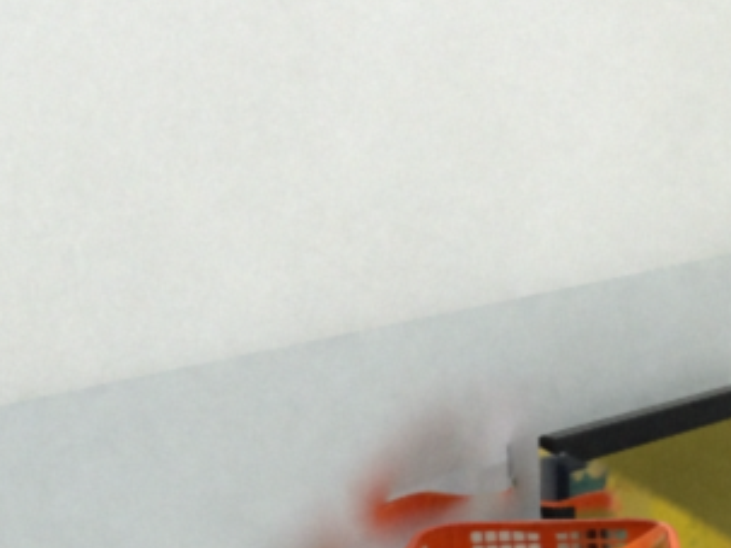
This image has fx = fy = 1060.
100 cm: is the point at (254,307) farther than that from the camera? -> No
Would you say the point at (51,85) or the point at (630,114) is farther from the camera? -> It's the point at (630,114).
Roughly how far is the point at (109,189) from the point at (56,380) in the actual scene? -> The distance is about 12.0 cm.
For this image, determine the depth of the point at (56,380). -> The point at (56,380) sits about 65.0 cm away.
